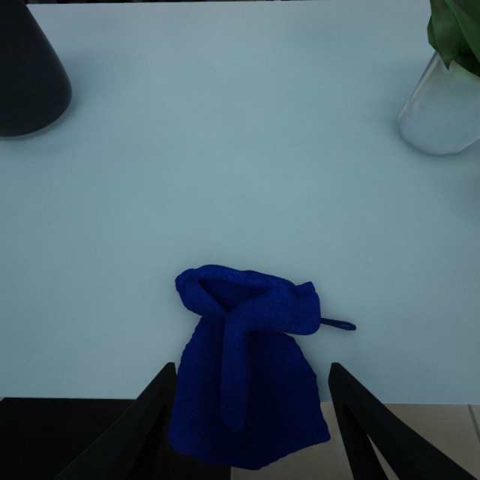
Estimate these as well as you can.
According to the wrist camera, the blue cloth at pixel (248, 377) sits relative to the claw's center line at 1.7 inches down.
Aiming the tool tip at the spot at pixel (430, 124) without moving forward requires 7.5 inches right and 4.8 inches up.
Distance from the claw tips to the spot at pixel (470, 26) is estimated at 10.7 inches.
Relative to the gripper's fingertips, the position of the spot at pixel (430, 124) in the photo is higher.
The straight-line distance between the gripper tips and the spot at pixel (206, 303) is 2.8 inches.
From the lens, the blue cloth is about 5.9 inches away.
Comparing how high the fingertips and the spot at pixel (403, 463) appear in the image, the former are higher.
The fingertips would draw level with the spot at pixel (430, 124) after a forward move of 7.4 inches.
